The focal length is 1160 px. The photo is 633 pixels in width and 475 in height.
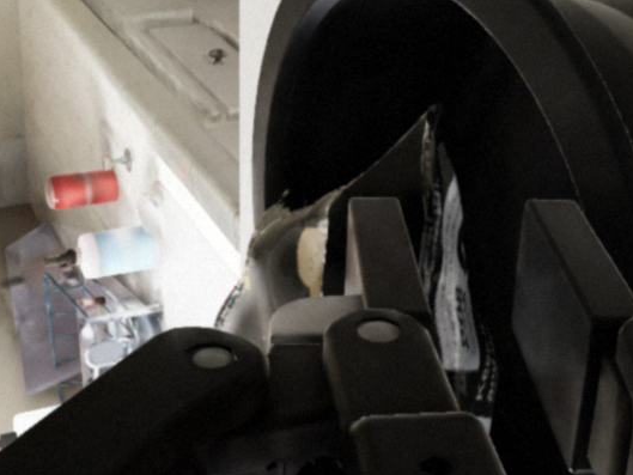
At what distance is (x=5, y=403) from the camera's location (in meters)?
2.024

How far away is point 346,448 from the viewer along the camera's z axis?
11.0 centimetres

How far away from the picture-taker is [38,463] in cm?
10.3

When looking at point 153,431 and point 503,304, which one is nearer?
point 153,431

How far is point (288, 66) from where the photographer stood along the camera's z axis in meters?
0.319

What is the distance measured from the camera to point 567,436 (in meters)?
0.146

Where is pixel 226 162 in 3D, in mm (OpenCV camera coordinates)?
(-120, -101, 1536)

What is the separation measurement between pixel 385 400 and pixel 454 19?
210 millimetres

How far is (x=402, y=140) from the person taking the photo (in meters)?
0.182

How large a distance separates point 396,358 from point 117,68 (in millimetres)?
1772

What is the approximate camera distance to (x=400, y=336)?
126mm

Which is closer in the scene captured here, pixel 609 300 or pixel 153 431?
pixel 153 431

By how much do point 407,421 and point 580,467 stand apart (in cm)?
4.8

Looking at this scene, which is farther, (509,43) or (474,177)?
(474,177)

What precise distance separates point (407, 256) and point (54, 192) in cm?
176.3

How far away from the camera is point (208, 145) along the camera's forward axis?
1581 millimetres

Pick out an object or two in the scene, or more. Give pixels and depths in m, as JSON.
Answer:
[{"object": "dish rack", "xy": [116, 324], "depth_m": 1.877}, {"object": "soap bottle", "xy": [131, 239], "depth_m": 1.708}, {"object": "red can", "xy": [61, 195], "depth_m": 1.858}]

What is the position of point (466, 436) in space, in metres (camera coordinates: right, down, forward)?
(0.013, 0.017, 0.102)
